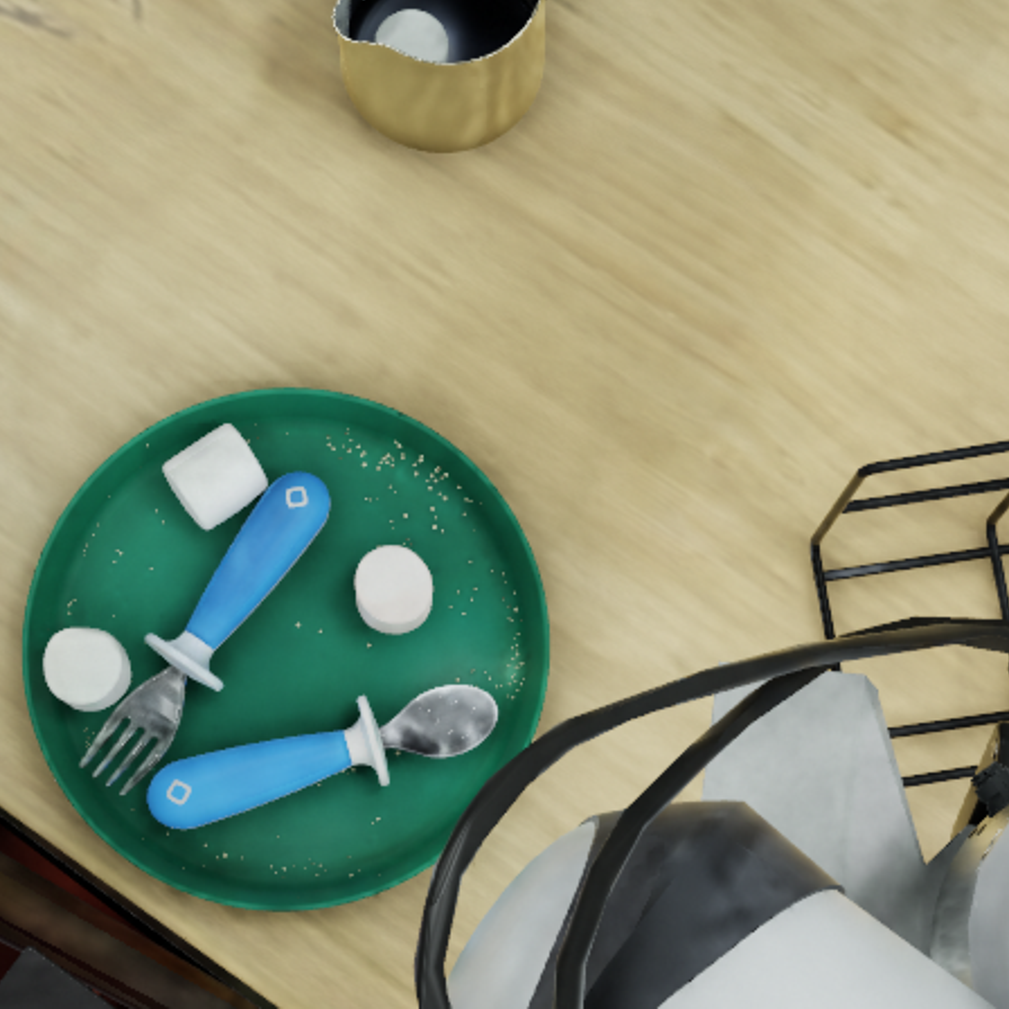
The true width of the white marshmallow at 408,584 is 3 cm.
From the image, the width of the white cylinder at 206,476 is estimated at 3 cm.
